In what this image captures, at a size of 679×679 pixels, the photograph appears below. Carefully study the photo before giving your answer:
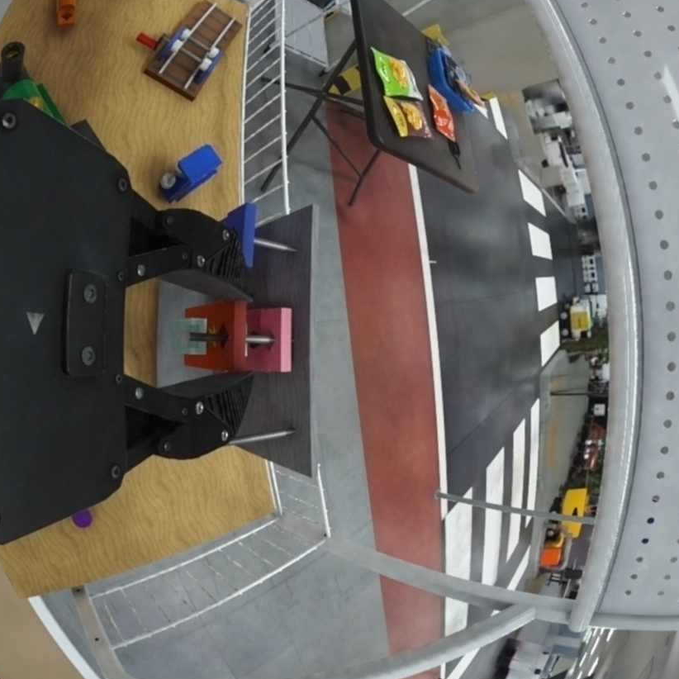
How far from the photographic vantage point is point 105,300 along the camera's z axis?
66 mm

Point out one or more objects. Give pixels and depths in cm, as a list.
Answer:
- screwdriver [71, 24]: 17.4 cm
- white rack [311, 21]: 120.1 cm
- track [182, 62]: 27.2 cm
- maroon yellow snack bag [411, 119]: 93.8 cm
- blue tray [442, 73]: 109.5 cm

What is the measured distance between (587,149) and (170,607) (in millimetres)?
1726

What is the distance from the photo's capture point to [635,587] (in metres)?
0.140

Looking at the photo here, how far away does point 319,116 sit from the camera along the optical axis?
5.583 feet

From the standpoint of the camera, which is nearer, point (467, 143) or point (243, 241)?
point (243, 241)

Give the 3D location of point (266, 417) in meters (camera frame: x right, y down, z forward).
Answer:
(-0.055, 0.059, 0.261)

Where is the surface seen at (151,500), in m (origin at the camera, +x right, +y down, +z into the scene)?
(-0.173, 0.150, 0.278)

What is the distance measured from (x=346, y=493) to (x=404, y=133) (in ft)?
5.619

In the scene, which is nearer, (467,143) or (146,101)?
(146,101)

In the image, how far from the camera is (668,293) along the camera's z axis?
127 millimetres

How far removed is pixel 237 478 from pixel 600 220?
1.231ft

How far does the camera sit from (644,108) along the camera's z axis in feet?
0.369

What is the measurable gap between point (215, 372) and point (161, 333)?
62mm

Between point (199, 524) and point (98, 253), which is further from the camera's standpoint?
point (199, 524)

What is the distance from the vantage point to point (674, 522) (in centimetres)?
12.6

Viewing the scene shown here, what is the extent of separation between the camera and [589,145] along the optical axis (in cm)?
13.0

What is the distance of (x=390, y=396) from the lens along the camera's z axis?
2118mm
